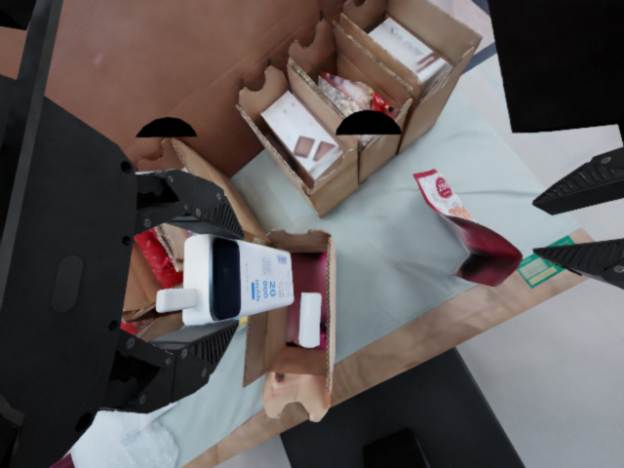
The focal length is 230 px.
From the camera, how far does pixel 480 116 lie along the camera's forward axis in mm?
522

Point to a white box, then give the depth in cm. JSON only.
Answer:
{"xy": [317, 158], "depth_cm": 40.9}

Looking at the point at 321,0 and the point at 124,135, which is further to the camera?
the point at 321,0

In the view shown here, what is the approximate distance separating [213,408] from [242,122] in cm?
63.8

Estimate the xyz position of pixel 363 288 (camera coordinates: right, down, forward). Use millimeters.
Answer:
(112, 118, 497)

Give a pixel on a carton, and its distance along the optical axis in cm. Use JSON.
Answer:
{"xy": [353, 58], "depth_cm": 42.7}

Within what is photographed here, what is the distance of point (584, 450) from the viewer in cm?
78.7

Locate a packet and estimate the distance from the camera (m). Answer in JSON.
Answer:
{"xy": [487, 263], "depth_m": 0.378}

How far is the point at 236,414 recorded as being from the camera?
19.45 inches

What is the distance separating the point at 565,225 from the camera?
455 mm

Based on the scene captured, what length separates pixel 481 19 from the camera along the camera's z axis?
1.129 metres

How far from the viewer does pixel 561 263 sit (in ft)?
0.585

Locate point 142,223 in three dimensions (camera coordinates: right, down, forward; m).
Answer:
(-0.068, -0.004, 0.092)

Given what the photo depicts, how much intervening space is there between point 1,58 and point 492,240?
2.200ft

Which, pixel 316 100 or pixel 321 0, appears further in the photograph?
pixel 321 0

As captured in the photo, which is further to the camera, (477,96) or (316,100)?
(477,96)

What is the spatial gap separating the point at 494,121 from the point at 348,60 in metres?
0.977

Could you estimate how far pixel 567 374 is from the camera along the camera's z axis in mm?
832

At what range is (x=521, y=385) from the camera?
849 mm

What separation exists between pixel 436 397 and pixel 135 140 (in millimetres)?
924
